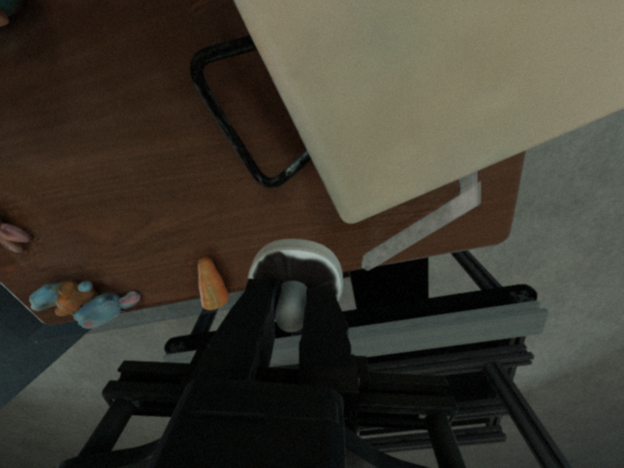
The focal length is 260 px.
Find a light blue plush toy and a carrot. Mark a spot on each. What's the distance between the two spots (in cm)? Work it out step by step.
Light blue plush toy: pixel (80, 308), depth ≈ 28.9 cm
Carrot: pixel (210, 294), depth ≈ 28.5 cm
Gap in the image plane ≈ 14.9 cm
Depth gap = 28.9 - 28.5 = 0.4 cm
Distance = √(gap in the image plane² + depth gap²) = √(14.9² + 0.4²) = 14.9 cm
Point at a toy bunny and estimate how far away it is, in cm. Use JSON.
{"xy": [7, 238], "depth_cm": 26.5}
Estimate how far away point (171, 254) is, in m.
0.29
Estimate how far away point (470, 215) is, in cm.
26.8
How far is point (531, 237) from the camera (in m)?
1.04
